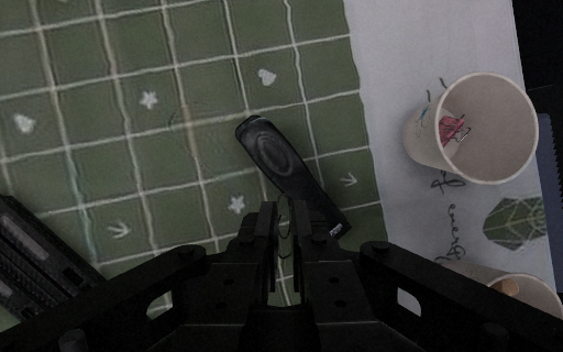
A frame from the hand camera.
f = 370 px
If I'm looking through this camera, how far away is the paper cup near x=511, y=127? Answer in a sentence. Along the camera's viewing axis, the paper cup near x=511, y=127 is 270 mm out.
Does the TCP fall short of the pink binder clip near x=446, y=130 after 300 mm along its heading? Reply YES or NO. NO.
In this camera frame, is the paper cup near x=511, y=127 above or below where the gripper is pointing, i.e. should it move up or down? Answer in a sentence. In the wrist camera image, pointing straight at the paper cup near x=511, y=127 requires the gripper to move up.
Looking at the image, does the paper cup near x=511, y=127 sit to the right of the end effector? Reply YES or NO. YES.
